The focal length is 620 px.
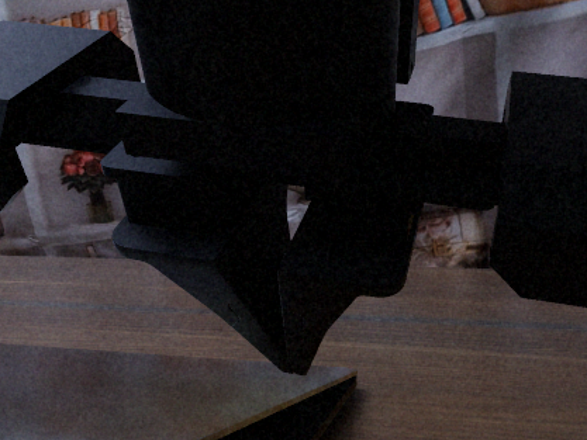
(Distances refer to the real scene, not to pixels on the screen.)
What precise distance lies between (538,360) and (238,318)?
0.33 metres

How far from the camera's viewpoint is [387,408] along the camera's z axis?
364 millimetres

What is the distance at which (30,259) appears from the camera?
99.9 centimetres

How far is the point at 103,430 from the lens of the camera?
20.4cm

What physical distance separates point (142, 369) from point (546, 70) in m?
0.63

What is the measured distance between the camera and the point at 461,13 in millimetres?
768

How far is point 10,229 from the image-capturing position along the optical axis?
1.02 m

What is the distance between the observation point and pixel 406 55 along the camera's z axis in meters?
0.15

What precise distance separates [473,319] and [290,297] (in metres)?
0.43

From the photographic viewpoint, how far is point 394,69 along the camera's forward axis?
0.448 ft

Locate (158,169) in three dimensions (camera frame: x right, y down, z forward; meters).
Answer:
(-0.030, -0.011, 0.145)

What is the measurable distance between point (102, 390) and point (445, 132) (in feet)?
0.68

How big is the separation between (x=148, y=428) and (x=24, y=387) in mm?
102

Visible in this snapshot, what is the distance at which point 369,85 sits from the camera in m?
0.13

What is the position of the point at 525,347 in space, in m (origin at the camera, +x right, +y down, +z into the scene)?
(0.181, 0.100, 0.461)

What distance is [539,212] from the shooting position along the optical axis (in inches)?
4.51

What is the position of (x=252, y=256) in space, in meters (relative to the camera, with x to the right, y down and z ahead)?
(-0.010, 0.010, 0.167)
